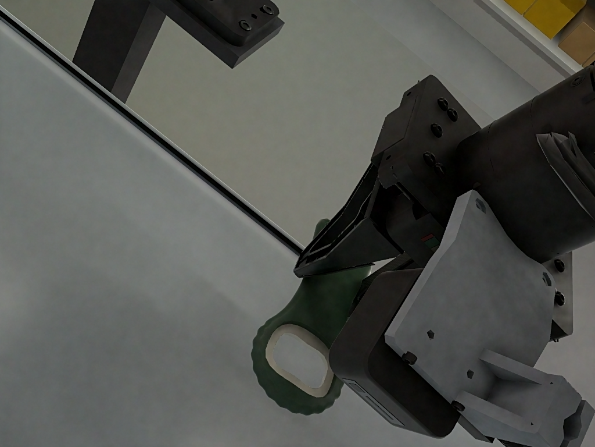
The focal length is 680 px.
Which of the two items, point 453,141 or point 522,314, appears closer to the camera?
point 522,314

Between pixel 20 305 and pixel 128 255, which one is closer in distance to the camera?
pixel 20 305

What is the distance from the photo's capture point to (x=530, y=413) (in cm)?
19.8

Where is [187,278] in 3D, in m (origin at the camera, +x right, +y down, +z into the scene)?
(-0.059, 0.030, 0.367)

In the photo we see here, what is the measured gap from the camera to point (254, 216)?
0.42 meters

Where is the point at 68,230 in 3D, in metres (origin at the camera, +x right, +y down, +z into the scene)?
(-0.117, 0.004, 0.347)

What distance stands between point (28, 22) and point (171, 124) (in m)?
0.44

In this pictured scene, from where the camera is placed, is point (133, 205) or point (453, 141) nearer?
point (453, 141)

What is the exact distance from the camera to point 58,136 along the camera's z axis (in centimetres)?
38.0

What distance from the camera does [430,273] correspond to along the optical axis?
20.9 cm

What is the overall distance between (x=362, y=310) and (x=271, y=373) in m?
0.07

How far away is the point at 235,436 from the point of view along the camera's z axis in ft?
1.07

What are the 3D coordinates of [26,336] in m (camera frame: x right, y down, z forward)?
(-0.121, 0.050, 0.304)

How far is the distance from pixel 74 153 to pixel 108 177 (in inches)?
0.91

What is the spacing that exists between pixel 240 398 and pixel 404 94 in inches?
6.66

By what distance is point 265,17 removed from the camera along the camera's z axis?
0.52 meters

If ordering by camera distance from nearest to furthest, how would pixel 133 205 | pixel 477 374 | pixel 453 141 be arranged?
pixel 477 374
pixel 453 141
pixel 133 205

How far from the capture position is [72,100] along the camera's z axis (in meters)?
0.40

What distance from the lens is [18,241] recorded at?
0.33 meters

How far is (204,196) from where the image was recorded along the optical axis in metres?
0.41

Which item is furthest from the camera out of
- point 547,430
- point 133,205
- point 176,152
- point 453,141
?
point 176,152

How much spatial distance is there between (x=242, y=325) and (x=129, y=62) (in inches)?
11.79

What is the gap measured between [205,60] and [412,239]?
1839mm
